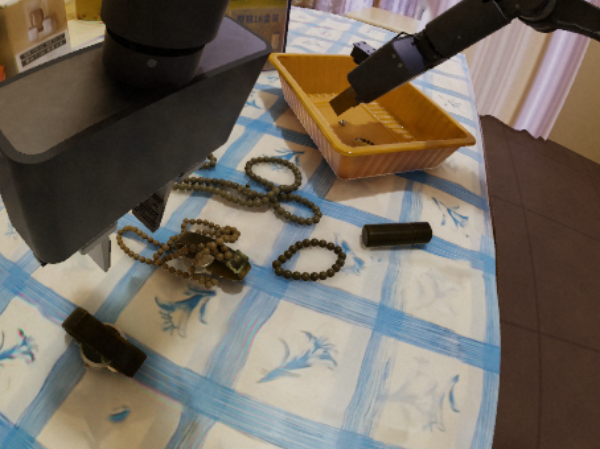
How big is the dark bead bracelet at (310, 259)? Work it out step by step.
Real size ≈ 6.3 cm
Edges: (277, 259), (344, 259)
Size in pixels = 344 − 277 = 67 px
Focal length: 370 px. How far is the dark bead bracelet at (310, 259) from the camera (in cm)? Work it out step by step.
Depth = focal length × real size ÷ size in pixels = 370 × 6.3 ÷ 67 = 34.8 cm
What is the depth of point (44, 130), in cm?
10.0
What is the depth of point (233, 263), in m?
0.30
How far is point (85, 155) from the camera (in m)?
0.11
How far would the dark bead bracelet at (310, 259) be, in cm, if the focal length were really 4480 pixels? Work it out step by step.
Depth = focal length × real size ÷ size in pixels = 4480 × 6.3 ÷ 67 = 421.3 cm
